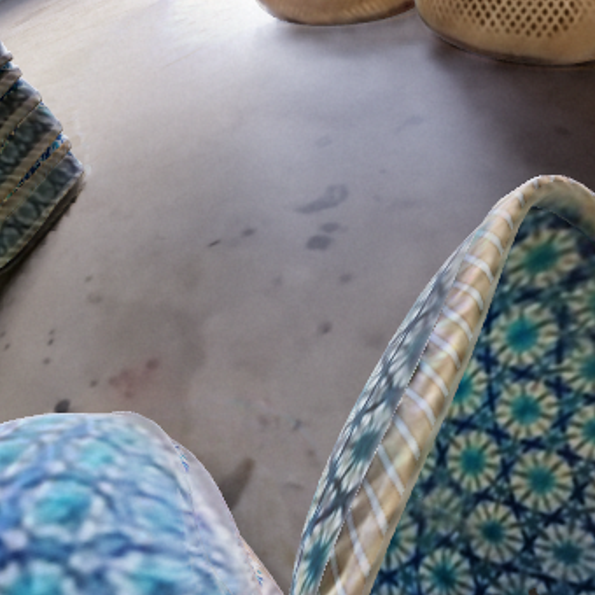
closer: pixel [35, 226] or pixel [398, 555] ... pixel [398, 555]
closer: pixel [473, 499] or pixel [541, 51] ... pixel [473, 499]
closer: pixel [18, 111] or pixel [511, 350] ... pixel [511, 350]
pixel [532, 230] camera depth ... 0.196 metres
